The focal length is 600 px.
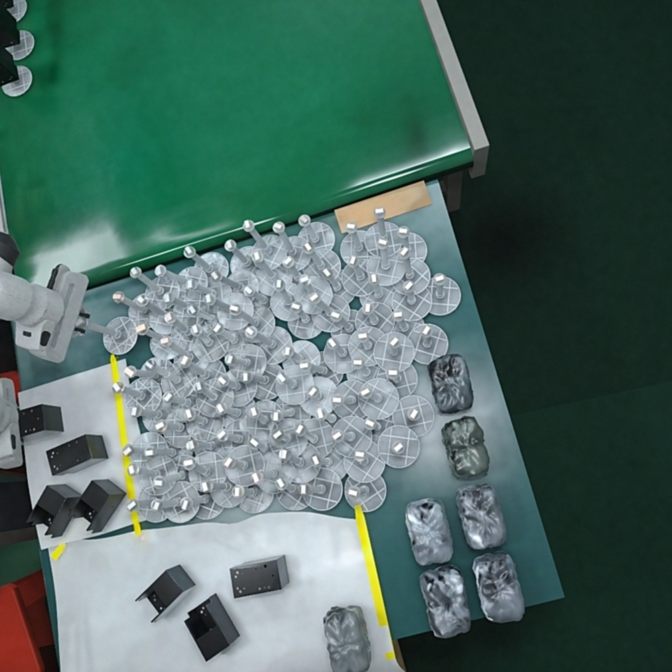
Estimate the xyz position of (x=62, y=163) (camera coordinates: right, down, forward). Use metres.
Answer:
(-0.762, -0.479, 1.669)

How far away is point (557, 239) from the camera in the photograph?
2119 millimetres

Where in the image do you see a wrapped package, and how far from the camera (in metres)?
[341, 642], 1.235 metres

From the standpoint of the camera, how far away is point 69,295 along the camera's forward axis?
1.293 meters

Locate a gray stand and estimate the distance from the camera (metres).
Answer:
(121, 328), 1.501 metres

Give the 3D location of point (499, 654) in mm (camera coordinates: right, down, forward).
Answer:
(517, 1005, 1890)

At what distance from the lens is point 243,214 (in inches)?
60.96

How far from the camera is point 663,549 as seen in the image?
187.1 cm

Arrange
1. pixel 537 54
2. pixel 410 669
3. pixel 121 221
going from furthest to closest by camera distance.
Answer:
pixel 537 54, pixel 410 669, pixel 121 221

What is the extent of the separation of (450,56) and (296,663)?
1.489 m

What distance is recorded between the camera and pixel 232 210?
1.556 m

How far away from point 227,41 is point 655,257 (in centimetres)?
154.5

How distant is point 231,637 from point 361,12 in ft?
5.177

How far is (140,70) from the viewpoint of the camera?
1683 millimetres

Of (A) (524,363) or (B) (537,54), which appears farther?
(B) (537,54)

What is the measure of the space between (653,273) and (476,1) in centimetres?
126.2

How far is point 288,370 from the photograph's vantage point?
1.459 m

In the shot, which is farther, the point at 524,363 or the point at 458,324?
the point at 524,363

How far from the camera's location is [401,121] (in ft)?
5.002
